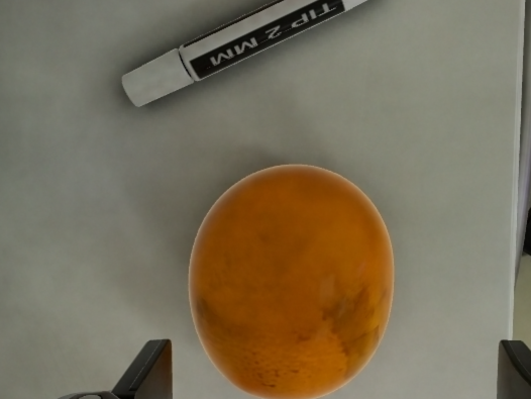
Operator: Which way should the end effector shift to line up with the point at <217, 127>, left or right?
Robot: Left
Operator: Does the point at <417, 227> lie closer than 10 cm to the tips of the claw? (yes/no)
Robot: No
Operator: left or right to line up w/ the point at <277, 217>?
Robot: Left
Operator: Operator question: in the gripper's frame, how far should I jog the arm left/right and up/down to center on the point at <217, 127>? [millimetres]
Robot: 49 mm to the left, 66 mm up
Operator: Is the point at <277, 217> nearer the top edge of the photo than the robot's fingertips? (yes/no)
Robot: Yes
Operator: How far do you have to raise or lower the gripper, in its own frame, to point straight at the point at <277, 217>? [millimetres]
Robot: 35 mm up
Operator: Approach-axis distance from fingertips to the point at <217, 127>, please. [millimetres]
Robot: 115 mm
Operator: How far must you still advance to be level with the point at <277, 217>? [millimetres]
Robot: 42 mm
